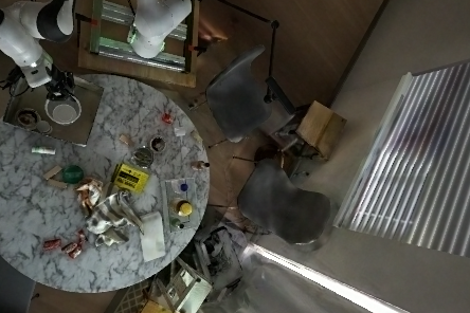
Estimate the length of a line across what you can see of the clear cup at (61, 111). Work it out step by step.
True size ≈ 12.5 cm
Opposite edges: (47, 114), (81, 108)
Size in pixels = √((81 − 47)² + (114 − 108)²) = 35 px
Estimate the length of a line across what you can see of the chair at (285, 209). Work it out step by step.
True size ≈ 62.5 cm
Opposite edges: (243, 185), (323, 230)
Size in pixels = √((323 − 243)² + (230 − 185)²) = 92 px
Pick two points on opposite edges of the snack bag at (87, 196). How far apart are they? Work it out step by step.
True size ≈ 11.5 cm
Opposite edges: (73, 189), (97, 201)
Size in pixels = √((97 − 73)² + (201 − 189)²) = 27 px
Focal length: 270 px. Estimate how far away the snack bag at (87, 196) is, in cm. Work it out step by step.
Depth = focal length × true size / size in pixels = 270 × 11.5 / 27 = 115.0 cm
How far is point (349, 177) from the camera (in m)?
2.138
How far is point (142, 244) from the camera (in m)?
1.381
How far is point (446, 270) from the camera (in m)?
1.324
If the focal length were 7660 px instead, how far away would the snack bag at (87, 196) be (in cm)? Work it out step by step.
Depth = focal length × true size / size in pixels = 7660 × 11.5 / 27 = 3262.6 cm
